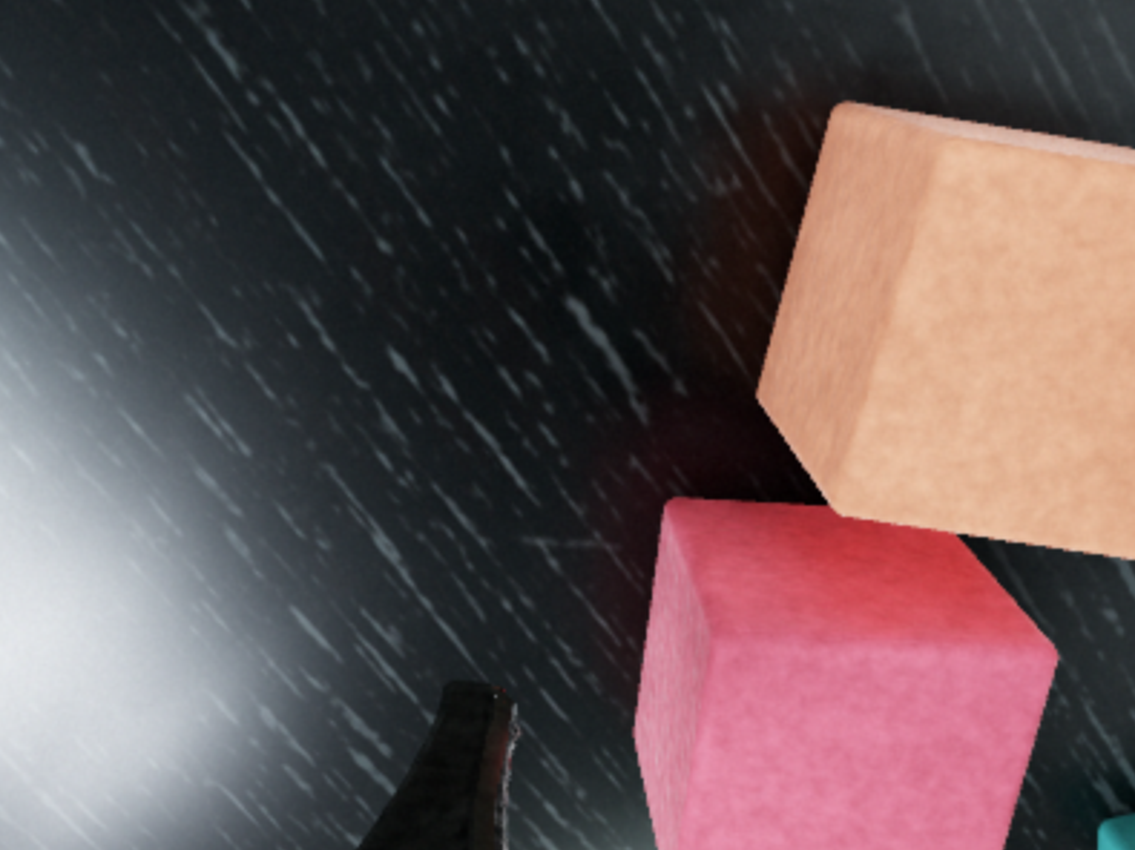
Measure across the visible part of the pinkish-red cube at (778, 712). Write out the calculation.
Physical size ~ 4.6 cm
Endpoints: (638, 694), (1031, 746)
Apparent size = sqrt((1031 - 638)**2 + (746 - 694)**2) = 396 px
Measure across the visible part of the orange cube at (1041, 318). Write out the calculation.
Physical size ~ 3.6 cm
Endpoints: (988, 536), (1085, 140)
Apparent size = sqrt((1085 - 988)**2 + (536 - 140)**2) = 408 px
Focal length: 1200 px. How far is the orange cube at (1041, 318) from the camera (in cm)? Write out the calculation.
Depth = focal length * physical size / apparent size = 1200 * 3.6 / 408 = 10.6 cm
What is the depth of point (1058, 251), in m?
0.102
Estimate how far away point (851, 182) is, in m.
0.120
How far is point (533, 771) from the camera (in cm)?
16.6
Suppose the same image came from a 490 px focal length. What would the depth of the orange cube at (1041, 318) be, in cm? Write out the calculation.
Depth = focal length * physical size / apparent size = 490 * 3.6 / 408 = 4.3 cm
